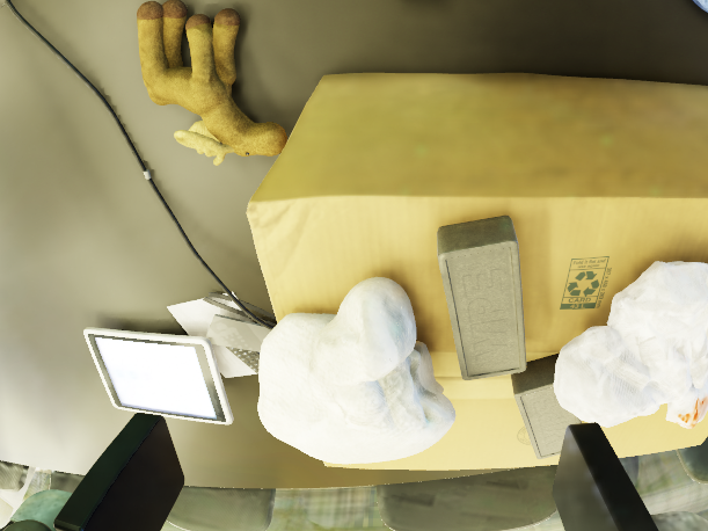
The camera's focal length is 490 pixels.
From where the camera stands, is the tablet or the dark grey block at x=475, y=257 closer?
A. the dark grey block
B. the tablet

A.

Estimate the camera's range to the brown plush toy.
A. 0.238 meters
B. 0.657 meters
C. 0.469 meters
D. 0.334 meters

C.

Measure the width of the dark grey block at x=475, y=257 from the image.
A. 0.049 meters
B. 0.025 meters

A.

